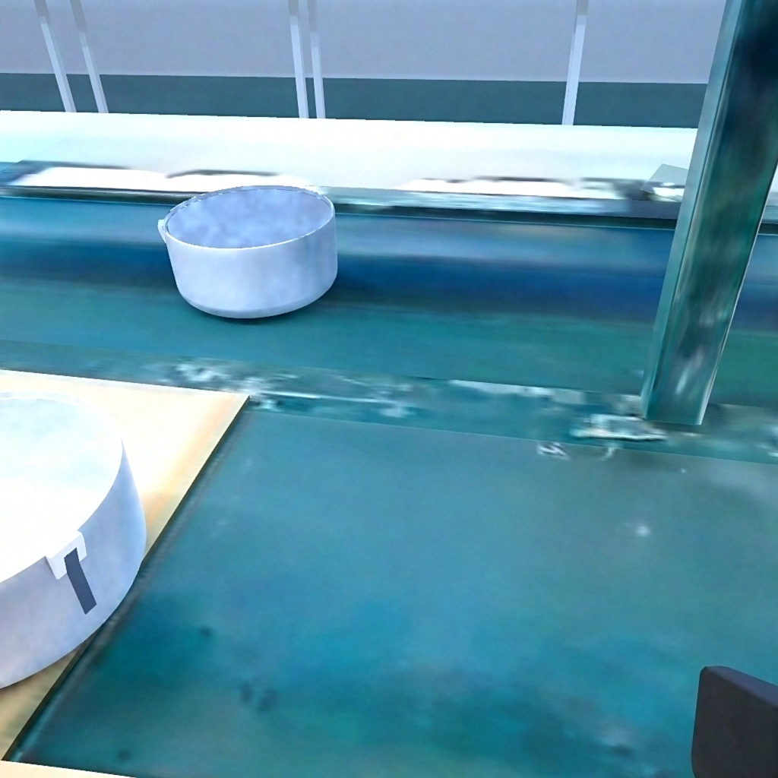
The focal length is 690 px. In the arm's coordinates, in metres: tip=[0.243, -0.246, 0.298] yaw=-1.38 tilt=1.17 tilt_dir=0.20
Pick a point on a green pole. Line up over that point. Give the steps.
Green pole: pixel (732, 210)
Spot straight below the gripper: below the picture
Gap right in the picture ≈ 0.217 m
Gap up in the picture ≈ 0.365 m
Picture right, in the arm's axes = (cos(yaw), sin(yaw)) = (cos(-1.38), sin(-1.38)) = (0.190, -0.982)
Picture up, in the arm's axes = (-sin(yaw), cos(yaw)) = (0.982, 0.190)
Move = gap right × picture right + gap up × picture up = 0.217 × (0.190, -0.982) + 0.365 × (0.982, 0.190) = (0.400, -0.144) m
Target = tip + move = (0.243, -0.246) + (0.400, -0.144) = (0.643, -0.390) m
Distance to move = √(0.400² + (-0.144)²) = 0.425 m
Lined up already (within 0.02 m)? 0.425 ≥ 0.02, so no
